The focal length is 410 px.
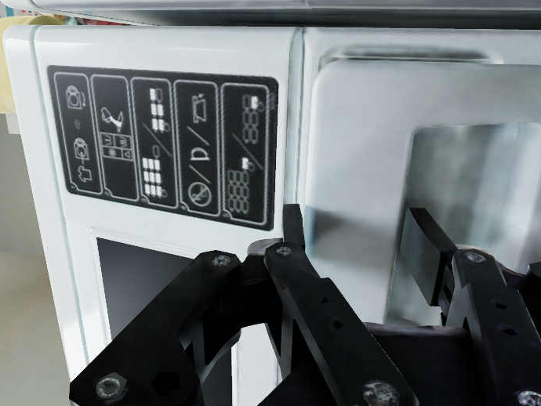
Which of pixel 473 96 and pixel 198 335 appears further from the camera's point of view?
pixel 473 96

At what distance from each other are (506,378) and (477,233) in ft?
0.348

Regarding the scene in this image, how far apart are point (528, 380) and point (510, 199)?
0.098m

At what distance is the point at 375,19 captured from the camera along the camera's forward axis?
34.7 centimetres

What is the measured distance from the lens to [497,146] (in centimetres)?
15.6

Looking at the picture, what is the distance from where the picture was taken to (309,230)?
0.164 m

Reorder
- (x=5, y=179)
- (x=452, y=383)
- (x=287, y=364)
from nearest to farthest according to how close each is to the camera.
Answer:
(x=452, y=383), (x=287, y=364), (x=5, y=179)

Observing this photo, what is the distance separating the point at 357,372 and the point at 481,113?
0.104 meters

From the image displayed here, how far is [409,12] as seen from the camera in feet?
0.908

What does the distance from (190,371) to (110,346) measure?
0.062 feet

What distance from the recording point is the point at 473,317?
0.091 meters

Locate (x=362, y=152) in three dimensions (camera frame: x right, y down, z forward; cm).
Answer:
(3.4, -1.9, 14.9)

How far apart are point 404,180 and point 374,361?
87mm

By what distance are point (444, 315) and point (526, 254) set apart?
48mm

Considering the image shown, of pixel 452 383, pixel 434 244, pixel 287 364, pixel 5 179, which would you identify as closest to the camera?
pixel 452 383

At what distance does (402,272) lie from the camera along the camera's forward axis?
0.632 ft

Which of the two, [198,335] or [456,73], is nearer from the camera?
[198,335]

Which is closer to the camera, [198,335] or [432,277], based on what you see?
[198,335]

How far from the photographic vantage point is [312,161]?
15.4 centimetres

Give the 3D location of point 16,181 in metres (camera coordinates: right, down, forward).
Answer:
(-0.817, -0.069, 1.283)

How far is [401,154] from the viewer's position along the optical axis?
5.75 inches

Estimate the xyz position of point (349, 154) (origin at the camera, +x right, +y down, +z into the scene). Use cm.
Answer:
(2.9, -1.8, 15.0)

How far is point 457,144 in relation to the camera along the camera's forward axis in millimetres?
166
